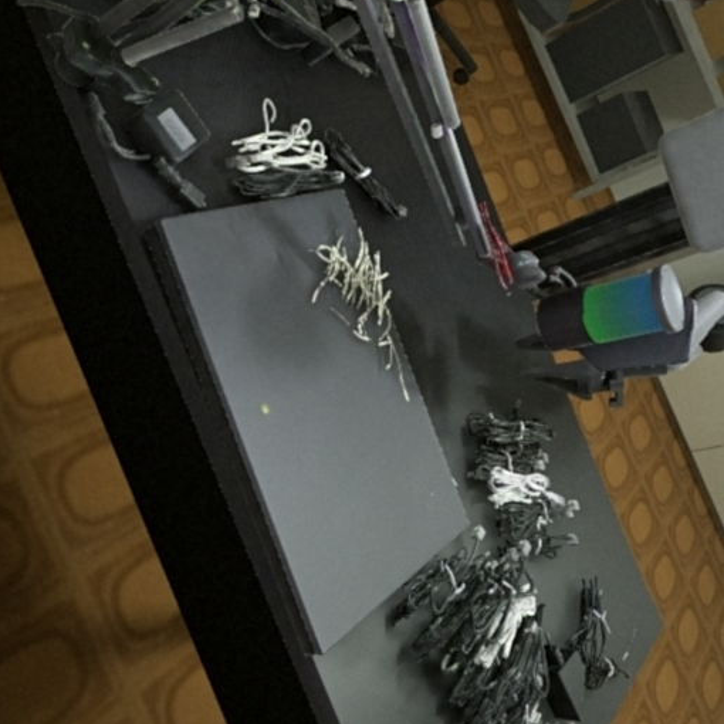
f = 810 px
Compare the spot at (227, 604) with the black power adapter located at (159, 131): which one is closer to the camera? In the depth comparison of the spot at (227, 604) and the black power adapter located at (159, 131), the closer one is the black power adapter located at (159, 131).
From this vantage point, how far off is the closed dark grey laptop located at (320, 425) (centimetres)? The closed dark grey laptop located at (320, 425) appears at a camera distance of 69.1 centimeters.
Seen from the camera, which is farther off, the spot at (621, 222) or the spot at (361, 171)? Between the spot at (621, 222) and the spot at (361, 171), the greater distance from the camera belongs to the spot at (621, 222).
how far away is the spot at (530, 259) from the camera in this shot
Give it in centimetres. Along the camera's viewing axis, the spot at (530, 259) is 66.6 centimeters out.
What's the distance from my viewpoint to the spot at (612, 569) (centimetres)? The distance from the camera to the spot at (612, 569) comes out to 105.9 centimeters.
